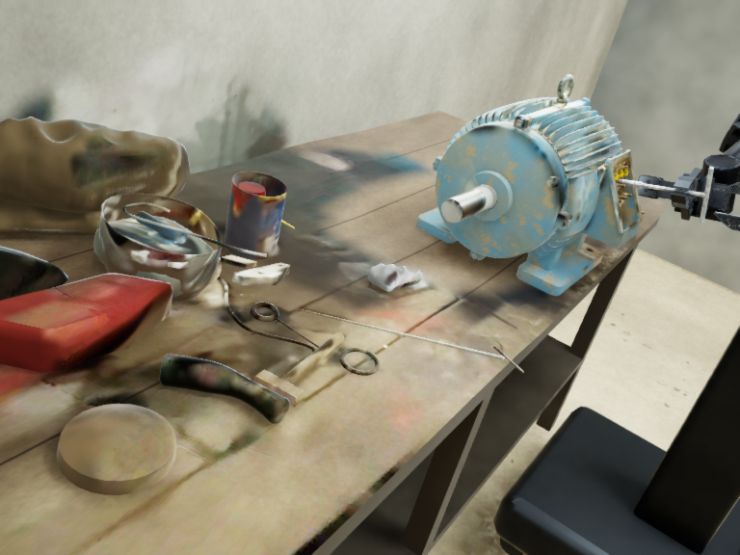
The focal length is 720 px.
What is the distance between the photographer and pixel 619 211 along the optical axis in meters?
1.355

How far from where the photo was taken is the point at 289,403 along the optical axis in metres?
0.891

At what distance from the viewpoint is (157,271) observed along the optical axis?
3.321 feet

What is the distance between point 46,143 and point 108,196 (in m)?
0.115

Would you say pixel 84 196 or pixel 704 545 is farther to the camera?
pixel 704 545

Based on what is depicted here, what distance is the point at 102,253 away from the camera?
1050mm

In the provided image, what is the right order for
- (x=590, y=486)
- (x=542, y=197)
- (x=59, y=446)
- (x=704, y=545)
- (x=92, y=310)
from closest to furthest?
(x=59, y=446), (x=92, y=310), (x=542, y=197), (x=704, y=545), (x=590, y=486)

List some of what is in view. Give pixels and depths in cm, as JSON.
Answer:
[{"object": "black curved strip", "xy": [170, 372], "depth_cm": 88.2}, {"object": "wooden hammer", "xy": [296, 396], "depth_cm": 91.8}, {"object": "round beige cover", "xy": [123, 466], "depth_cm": 73.8}, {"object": "blue electric motor", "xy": [553, 165], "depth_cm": 128.0}]

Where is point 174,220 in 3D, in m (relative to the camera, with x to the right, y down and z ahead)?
(-0.320, -0.094, 1.178)

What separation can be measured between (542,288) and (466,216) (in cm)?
26.6

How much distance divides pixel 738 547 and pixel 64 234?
1.742 m

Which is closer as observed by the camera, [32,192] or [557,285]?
[32,192]

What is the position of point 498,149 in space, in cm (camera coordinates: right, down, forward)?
(23.6, -23.4, 131.7)

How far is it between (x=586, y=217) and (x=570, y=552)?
85.3 centimetres

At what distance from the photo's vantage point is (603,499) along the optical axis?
1.859 meters

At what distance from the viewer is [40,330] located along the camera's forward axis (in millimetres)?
847

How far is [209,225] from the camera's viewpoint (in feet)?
3.750

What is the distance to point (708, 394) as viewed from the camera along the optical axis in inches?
64.29
